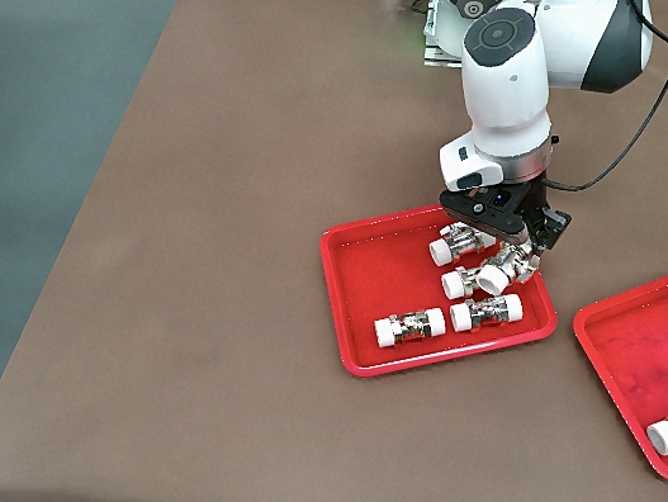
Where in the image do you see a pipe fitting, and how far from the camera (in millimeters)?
[508,257], 749 millimeters

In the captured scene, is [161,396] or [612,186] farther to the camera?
[612,186]

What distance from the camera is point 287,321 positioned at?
88.1 cm

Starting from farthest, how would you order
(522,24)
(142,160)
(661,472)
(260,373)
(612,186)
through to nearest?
(142,160) → (612,186) → (260,373) → (661,472) → (522,24)

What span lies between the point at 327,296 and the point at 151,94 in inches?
23.95

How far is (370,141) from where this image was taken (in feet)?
3.404

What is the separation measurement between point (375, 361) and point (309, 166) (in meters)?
0.399

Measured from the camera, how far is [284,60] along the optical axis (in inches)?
45.84

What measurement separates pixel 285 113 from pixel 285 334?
18.39 inches

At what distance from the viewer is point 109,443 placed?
2.690 feet

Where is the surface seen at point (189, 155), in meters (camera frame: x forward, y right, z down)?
(1.066, -0.281, -0.187)

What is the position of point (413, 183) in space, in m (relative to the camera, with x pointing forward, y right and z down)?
(0.982, 0.147, -0.124)

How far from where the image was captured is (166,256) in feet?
3.158

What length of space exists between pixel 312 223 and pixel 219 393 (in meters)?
0.326

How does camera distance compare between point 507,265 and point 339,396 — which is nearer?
point 507,265

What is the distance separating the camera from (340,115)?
3.527ft

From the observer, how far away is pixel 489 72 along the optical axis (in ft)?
1.703

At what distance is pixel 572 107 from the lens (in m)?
1.027
